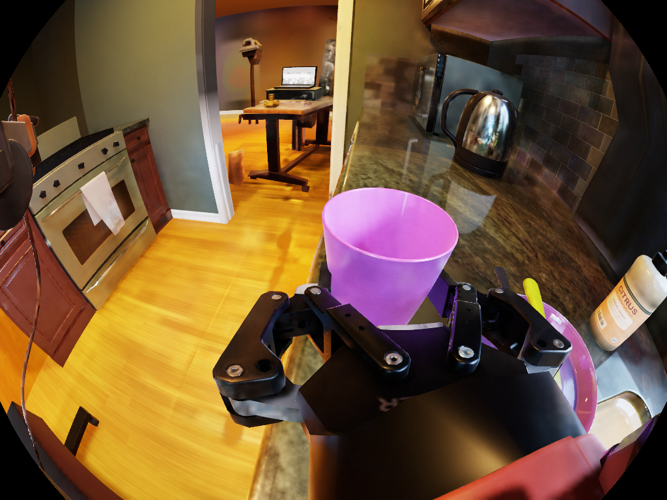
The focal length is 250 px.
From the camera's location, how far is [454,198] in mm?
424

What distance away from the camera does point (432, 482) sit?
0.98 inches

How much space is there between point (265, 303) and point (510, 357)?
0.105 metres

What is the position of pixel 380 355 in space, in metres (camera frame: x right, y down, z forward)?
(0.015, 0.033, 0.072)

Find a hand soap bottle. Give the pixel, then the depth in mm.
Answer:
(607, 320), 170 mm

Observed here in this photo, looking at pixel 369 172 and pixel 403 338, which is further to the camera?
pixel 369 172

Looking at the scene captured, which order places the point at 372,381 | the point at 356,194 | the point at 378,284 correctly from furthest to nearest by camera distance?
the point at 356,194 > the point at 378,284 > the point at 372,381

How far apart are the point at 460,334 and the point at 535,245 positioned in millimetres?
395

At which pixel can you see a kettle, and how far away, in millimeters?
[489, 133], 468 millimeters

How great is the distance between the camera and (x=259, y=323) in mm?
93

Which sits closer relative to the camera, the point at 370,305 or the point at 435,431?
the point at 435,431

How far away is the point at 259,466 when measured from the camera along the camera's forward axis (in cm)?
12.8

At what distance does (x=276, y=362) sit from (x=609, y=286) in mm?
562

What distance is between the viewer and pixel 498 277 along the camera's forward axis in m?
0.235

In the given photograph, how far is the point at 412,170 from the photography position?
506mm

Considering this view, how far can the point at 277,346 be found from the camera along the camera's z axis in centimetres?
11.4

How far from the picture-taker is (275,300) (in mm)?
111

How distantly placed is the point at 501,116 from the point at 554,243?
31.1 centimetres

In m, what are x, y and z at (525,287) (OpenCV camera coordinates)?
(0.211, 0.041, 0.220)
